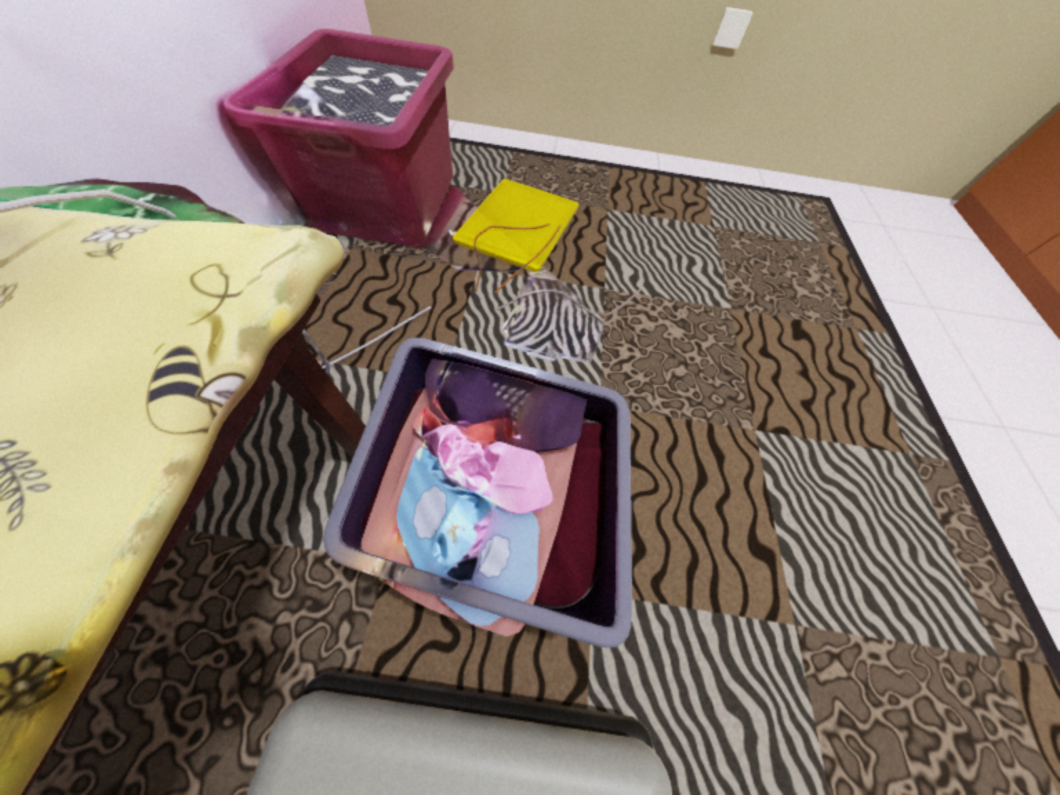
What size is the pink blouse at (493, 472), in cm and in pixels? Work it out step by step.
Physical size ≈ 17.9 cm
Edge pixels: (434, 453), (551, 492)
Size in the image = √((551 - 434)² + (492 - 453)²) = 123 px
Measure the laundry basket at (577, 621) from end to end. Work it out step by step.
Physical size ≈ 40.8 cm
Edge pixels: (360, 440), (630, 526)
Size in the image = √((630 - 360)² + (526 - 440)²) = 283 px
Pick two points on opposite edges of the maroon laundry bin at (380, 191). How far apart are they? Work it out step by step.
Physical size ≈ 57.3 cm
Edge pixels: (229, 115), (451, 150)
Size in the image = √((451 - 229)² + (150 - 115)²) = 225 px
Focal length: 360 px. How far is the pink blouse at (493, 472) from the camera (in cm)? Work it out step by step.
Depth = focal length × physical size / size in the image = 360 × 17.9 / 123 = 52.4 cm
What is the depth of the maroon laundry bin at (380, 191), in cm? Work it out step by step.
Depth = focal length × physical size / size in the image = 360 × 57.3 / 225 = 91.7 cm
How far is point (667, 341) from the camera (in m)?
0.97
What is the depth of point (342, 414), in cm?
56.9
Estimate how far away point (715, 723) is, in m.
0.58
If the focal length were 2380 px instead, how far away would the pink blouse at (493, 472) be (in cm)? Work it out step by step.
Depth = focal length × physical size / size in the image = 2380 × 17.9 / 123 = 346.4 cm
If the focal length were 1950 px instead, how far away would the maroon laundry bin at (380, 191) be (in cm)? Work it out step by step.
Depth = focal length × physical size / size in the image = 1950 × 57.3 / 225 = 496.6 cm
